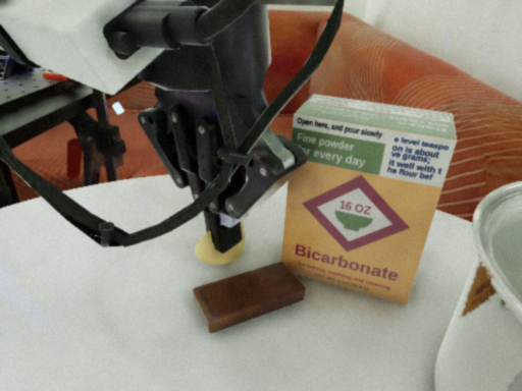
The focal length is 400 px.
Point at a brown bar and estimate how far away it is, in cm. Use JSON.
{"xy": [264, 297], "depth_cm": 25.5}
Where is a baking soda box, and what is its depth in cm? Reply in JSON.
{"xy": [379, 241], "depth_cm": 25.4}
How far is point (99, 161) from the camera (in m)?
0.614
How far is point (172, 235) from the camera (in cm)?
32.6
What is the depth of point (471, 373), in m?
0.171
